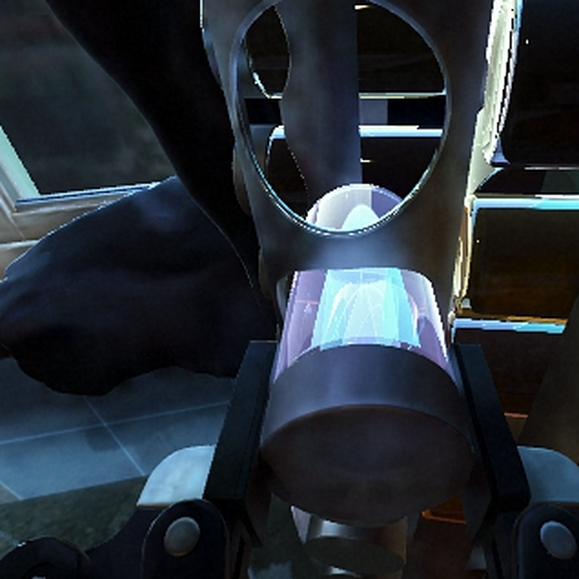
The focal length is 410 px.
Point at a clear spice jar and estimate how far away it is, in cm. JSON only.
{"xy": [323, 325], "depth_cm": 8.7}
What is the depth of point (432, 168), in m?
0.091
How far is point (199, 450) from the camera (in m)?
0.078
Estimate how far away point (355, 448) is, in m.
0.076
